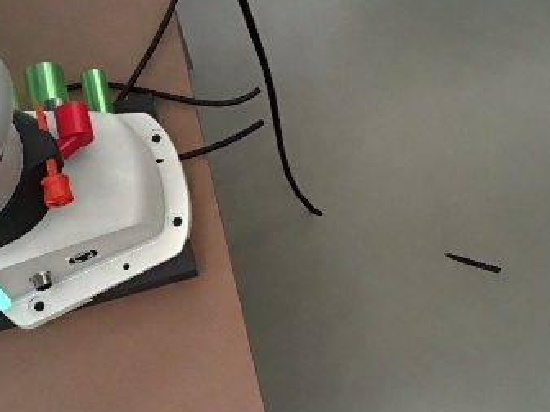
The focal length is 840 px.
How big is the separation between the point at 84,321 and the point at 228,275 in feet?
0.429

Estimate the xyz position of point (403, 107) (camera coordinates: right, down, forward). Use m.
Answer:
(0.240, -0.185, 1.565)

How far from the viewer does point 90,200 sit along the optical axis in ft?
2.116

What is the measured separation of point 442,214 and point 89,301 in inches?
35.82

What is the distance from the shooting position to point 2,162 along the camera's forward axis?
56.3 cm

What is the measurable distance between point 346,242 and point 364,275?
2.65 inches

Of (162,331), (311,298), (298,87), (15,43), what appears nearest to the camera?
(162,331)

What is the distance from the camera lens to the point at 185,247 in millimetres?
713

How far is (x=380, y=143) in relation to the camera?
154.5 cm

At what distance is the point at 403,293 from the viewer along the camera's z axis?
1.455 m

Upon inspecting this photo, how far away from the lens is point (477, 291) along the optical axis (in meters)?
1.449

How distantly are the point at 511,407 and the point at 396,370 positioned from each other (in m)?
0.199

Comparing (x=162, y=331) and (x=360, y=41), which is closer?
(x=162, y=331)

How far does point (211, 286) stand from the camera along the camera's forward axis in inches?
29.01

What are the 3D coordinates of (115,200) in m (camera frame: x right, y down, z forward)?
(-0.124, -0.004, 0.657)

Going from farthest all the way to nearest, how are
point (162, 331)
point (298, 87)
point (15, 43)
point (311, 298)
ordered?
1. point (298, 87)
2. point (311, 298)
3. point (15, 43)
4. point (162, 331)

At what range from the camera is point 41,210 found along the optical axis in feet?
2.020

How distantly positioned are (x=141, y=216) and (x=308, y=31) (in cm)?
102.7

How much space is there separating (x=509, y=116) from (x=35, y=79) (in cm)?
105.1

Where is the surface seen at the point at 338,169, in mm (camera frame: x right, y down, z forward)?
(115, -67, 1533)

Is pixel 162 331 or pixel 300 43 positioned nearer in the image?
pixel 162 331

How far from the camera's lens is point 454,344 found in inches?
56.03

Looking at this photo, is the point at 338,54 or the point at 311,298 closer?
the point at 311,298
